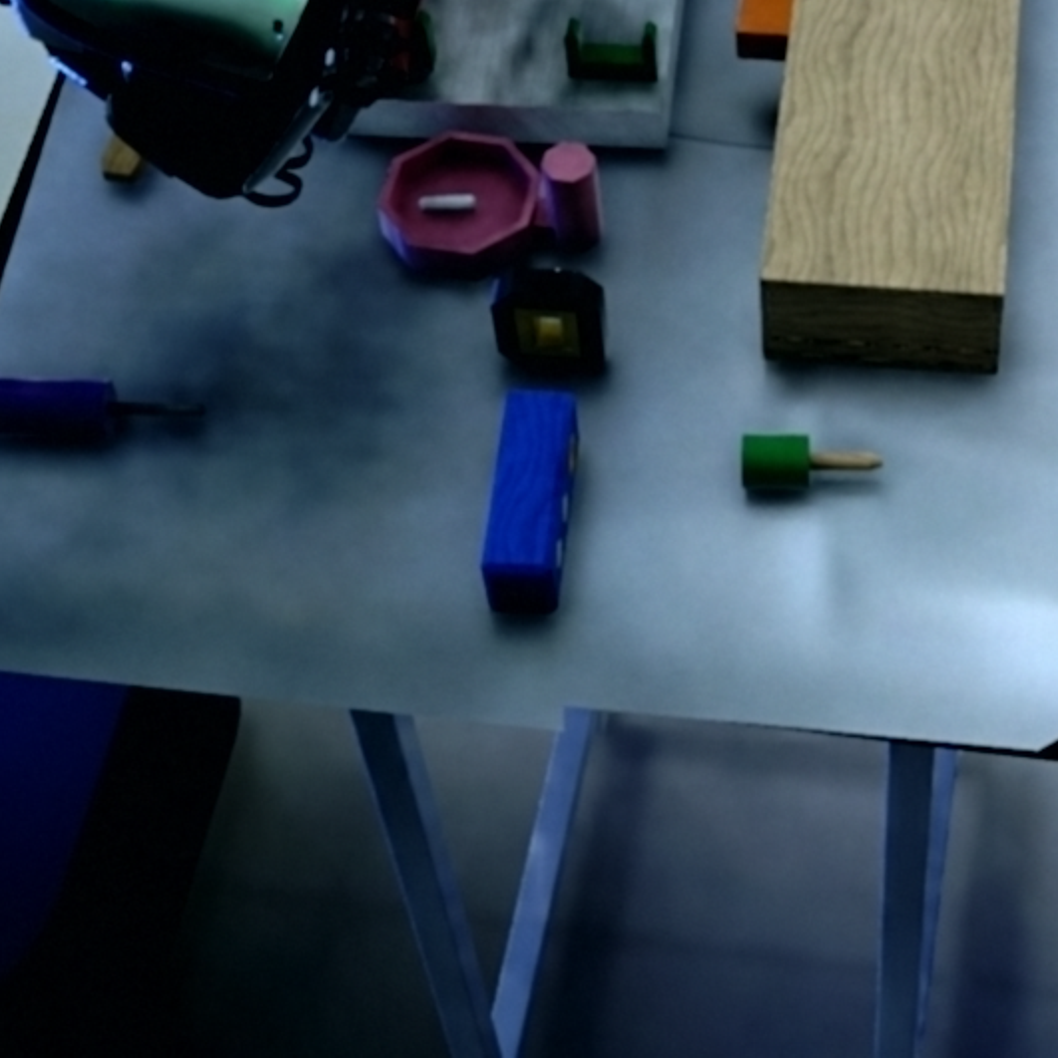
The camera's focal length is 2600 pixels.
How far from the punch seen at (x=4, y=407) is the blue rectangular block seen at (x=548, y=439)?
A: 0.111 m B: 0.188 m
B
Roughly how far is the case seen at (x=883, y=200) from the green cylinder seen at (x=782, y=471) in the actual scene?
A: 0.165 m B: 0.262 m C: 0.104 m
C
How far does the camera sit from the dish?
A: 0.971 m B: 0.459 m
A
